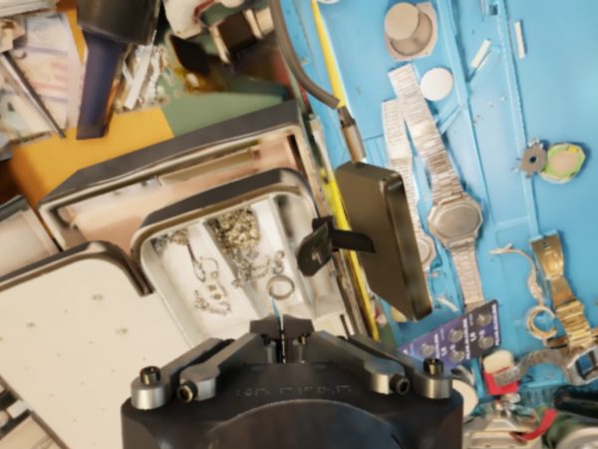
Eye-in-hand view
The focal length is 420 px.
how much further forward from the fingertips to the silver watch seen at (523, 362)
~10.4 cm
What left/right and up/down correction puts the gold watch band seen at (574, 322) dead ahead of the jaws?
Right: 23.7 cm, down: 3.1 cm
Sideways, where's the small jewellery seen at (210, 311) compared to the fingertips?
Left: 4.2 cm
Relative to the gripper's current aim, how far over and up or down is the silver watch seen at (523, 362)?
Right: 21.2 cm, down: 7.1 cm
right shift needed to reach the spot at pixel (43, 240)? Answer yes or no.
No
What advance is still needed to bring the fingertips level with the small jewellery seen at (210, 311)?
~4.6 cm
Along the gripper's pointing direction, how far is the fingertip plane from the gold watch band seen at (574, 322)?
~8.4 cm
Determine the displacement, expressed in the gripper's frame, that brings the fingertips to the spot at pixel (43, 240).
Left: 14.8 cm, up: 3.9 cm, forward: 4.9 cm
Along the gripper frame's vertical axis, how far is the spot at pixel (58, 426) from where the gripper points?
Down: 8.4 cm
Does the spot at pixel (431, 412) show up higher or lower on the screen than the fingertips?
Lower
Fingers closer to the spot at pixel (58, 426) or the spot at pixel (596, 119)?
The spot at pixel (58, 426)
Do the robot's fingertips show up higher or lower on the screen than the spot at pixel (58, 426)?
Higher
